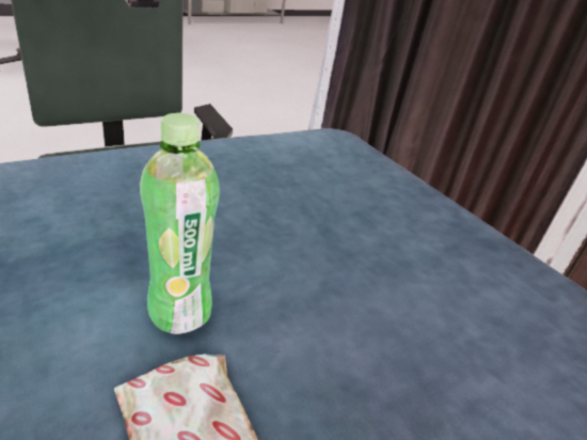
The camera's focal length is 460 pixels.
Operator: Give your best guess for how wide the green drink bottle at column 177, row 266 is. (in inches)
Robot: 2.2
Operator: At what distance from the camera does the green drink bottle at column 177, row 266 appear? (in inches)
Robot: 15.8
